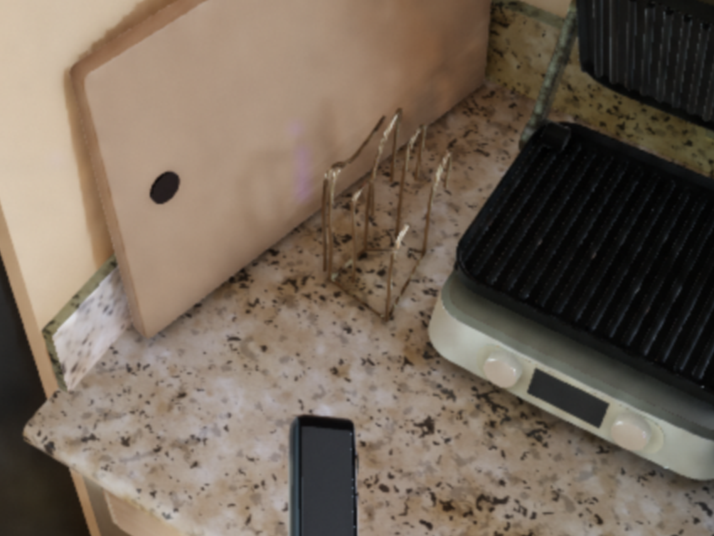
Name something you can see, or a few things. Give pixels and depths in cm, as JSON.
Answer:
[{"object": "open contact grill", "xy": [628, 268], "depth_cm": 107.7}, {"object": "wire rack", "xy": [330, 257], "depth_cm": 113.5}]

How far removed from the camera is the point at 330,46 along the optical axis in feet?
3.55

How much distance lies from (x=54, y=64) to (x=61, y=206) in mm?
133

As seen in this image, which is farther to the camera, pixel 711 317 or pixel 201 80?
pixel 711 317

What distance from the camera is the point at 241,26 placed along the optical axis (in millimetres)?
976

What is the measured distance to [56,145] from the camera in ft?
3.00

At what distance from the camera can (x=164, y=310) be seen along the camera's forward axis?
1.11m

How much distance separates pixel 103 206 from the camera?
99.2 cm

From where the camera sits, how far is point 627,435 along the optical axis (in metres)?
1.01

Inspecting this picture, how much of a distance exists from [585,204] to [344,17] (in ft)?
0.91

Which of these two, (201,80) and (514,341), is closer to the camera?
(201,80)

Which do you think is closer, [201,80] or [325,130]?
[201,80]

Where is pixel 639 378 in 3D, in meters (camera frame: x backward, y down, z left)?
(-1.026, 0.092, -0.236)

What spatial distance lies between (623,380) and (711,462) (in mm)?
97

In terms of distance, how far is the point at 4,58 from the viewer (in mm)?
812

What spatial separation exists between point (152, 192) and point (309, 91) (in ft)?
0.61

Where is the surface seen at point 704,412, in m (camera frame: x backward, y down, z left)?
(-1.008, 0.118, -0.286)

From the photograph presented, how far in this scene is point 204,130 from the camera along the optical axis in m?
1.01
